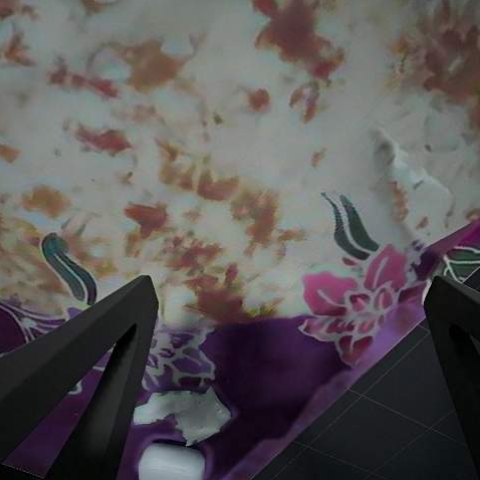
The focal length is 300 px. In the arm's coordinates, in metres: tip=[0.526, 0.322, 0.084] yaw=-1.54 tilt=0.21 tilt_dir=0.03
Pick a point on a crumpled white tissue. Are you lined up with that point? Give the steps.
Crumpled white tissue: pixel (208, 412)
Spot straight below the gripper: (282, 209)
Offset right in the image ~ -0.054 m
Offset up in the image ~ -0.154 m
Image right, in the arm's axes = (cos(yaw), sin(yaw)) = (cos(-1.54), sin(-1.54)) = (0.031, -1.000)
Image up, in the arm's axes = (-sin(yaw), cos(yaw)) = (1.000, 0.031)
Move = offset right * image right + offset up * image up = -0.054 * (0.031, -1.000) + (-0.154) * (1.000, 0.031) = (-0.156, 0.049) m
Goal = tip + move = (0.526, 0.322) + (-0.156, 0.049) = (0.370, 0.371) m
Length of the move = sqrt((-0.156)**2 + 0.049**2) = 0.164 m
Lined up (within 0.02 m)? 0.164 >= 0.02, so no
